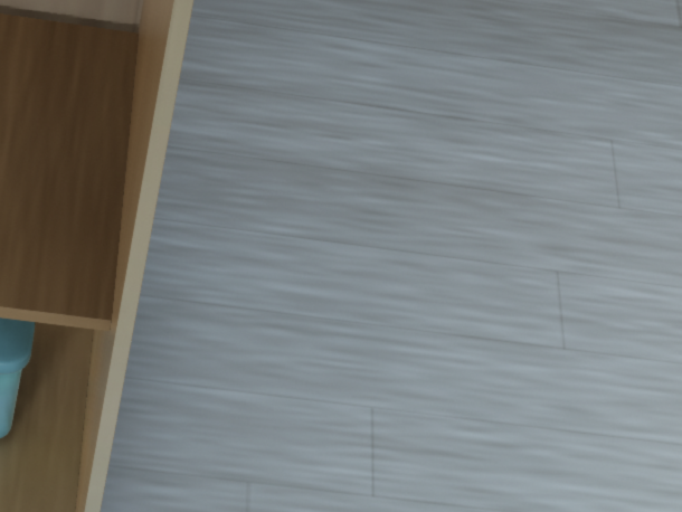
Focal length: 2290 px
Depth estimate for the spot at (329,344), please. Answer in a sentence. -> The distance between the lens and the spot at (329,344) is 4.09 m.
Which has the larger depth value, the spot at (166,68) or the spot at (353,187)? Answer in a sentence. -> Ranking the spot at (166,68) and the spot at (353,187) by depth, the farther comes out as the spot at (353,187).
Along the viewing direction, how far away is the spot at (656,363)? Answer in a sentence. -> The spot at (656,363) has a depth from the camera of 4.21 m.
What's the depth of the spot at (154,451) in this frame? Answer in a sentence. -> The camera is separated from the spot at (154,451) by 3.85 m.
The spot at (349,237) — depth? Answer in a sentence. -> Seen from the camera, the spot at (349,237) lies at a depth of 4.30 m.
Give me the range from the camera to the spot at (571,419). Answer in a sentence. -> The spot at (571,419) has a depth from the camera of 4.07 m.
